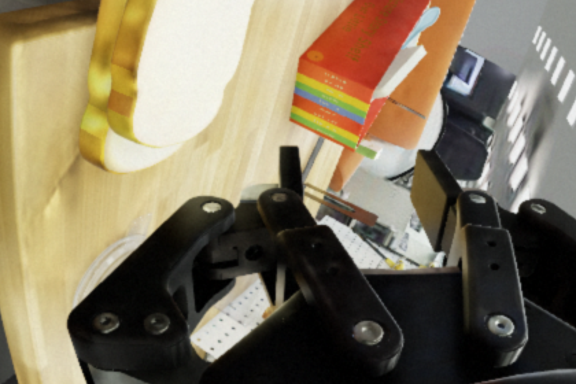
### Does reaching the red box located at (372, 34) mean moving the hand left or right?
Confirmed: right.

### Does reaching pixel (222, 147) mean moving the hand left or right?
Confirmed: left.

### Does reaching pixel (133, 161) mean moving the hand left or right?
Confirmed: left.

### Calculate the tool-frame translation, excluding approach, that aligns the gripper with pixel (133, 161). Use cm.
Move 11.8 centimetres left and 4.2 centimetres down.

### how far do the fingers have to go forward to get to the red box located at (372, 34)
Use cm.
Around 42.5 centimetres forward.

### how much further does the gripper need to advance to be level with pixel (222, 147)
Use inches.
9.7 inches from the fingertips.

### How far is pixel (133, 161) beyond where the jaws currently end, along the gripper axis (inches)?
About 3.4 inches along the axis.

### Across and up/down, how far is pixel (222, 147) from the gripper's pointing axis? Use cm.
It's 8.5 centimetres left and 10.0 centimetres down.

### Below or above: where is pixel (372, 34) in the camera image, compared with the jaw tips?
In the camera image, pixel (372, 34) is above the jaw tips.

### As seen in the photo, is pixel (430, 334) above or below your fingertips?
In the photo, pixel (430, 334) is below the fingertips.

